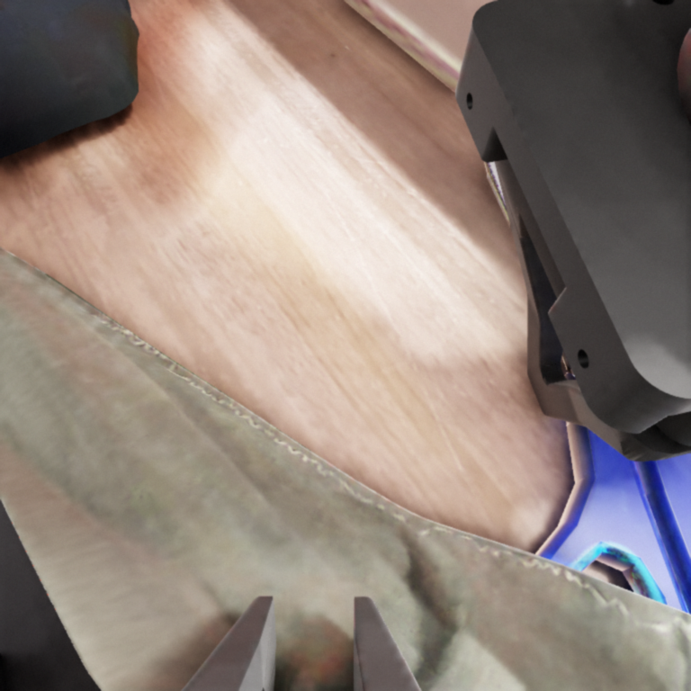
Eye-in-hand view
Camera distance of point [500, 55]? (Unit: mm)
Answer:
That's 85 millimetres.
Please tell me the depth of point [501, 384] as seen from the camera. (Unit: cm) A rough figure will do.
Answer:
17 centimetres or so.
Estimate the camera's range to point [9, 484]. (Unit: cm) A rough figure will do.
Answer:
Approximately 13 centimetres.
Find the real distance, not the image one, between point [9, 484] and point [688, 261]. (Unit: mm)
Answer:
Somewhere around 138 millimetres.
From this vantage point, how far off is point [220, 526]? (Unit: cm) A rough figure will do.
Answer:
Looks like 13 centimetres.
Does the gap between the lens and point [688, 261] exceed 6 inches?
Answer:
no
